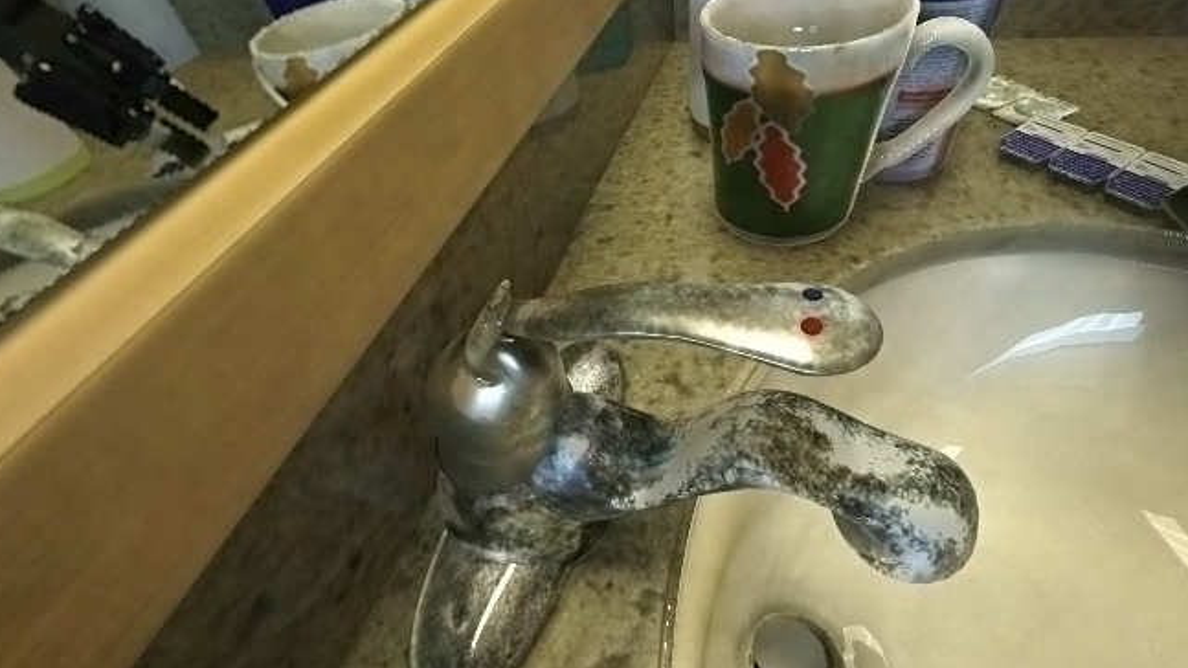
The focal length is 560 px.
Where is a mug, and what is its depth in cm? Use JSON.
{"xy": [766, 41], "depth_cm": 29.9}
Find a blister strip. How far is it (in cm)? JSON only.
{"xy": [1122, 162], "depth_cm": 30.2}
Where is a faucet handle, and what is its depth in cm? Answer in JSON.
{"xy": [494, 362], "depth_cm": 15.0}
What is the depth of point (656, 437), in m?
0.18
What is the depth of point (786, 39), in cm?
29.8
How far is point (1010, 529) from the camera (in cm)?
32.8
